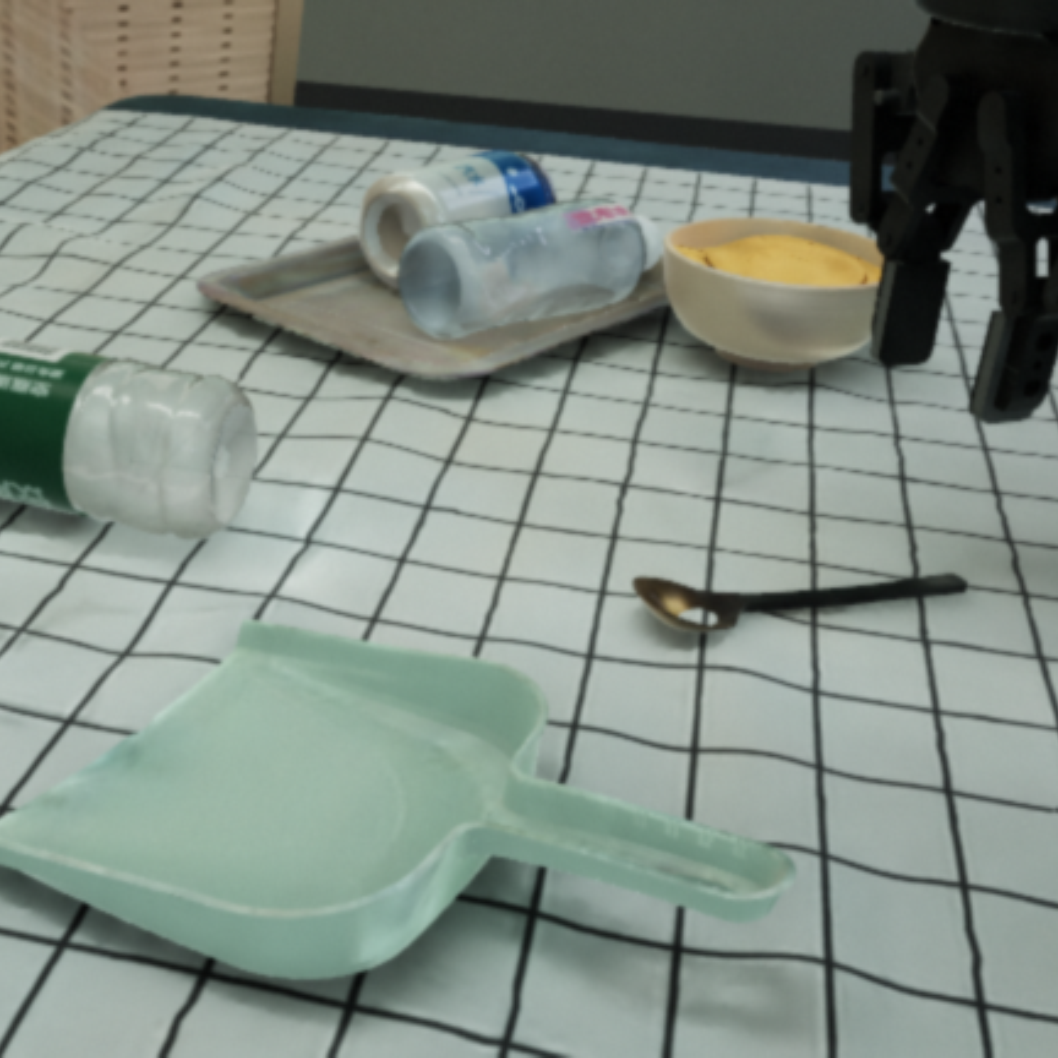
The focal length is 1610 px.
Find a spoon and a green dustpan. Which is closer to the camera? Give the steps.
Spoon: at (674, 593), depth ≈ 57.4 cm
Green dustpan: at (258, 780), depth ≈ 46.6 cm
Comparison: 46.6 < 57.4
Closer to the camera: green dustpan
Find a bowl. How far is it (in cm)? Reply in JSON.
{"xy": [792, 336], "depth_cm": 75.5}
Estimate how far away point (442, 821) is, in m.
0.454
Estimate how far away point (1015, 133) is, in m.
0.494
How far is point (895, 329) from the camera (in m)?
0.570
